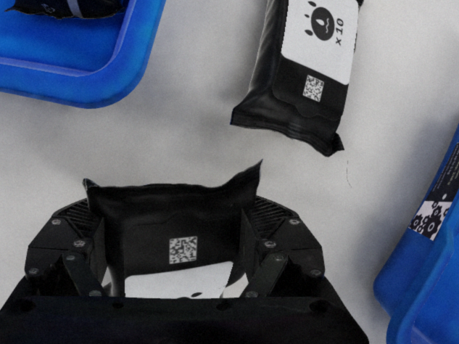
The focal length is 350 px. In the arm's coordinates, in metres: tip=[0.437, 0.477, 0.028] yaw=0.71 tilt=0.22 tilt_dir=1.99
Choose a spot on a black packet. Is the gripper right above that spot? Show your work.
Black packet: at (302, 55)
Where the gripper would land: (172, 197)
Offset right in the picture ~ 0.074 m
Offset up in the picture ~ 0.086 m
Picture right, in the arm's axes = (cos(yaw), sin(yaw)) = (cos(0.71), sin(0.71)) = (0.758, 0.652)
Picture up, in the arm's axes = (-sin(yaw), cos(yaw)) = (-0.652, 0.758)
Move = offset right * picture right + offset up * picture up = 0.074 * (0.758, 0.652) + 0.086 * (-0.652, 0.758) = (0.000, 0.113) m
Goal = tip + move = (0.437, 0.477) + (0.000, 0.113) = (0.437, 0.590) m
Distance to move = sqrt(0.000**2 + 0.113**2) = 0.113 m
Lined up (within 0.02 m)? 0.113 >= 0.02, so no
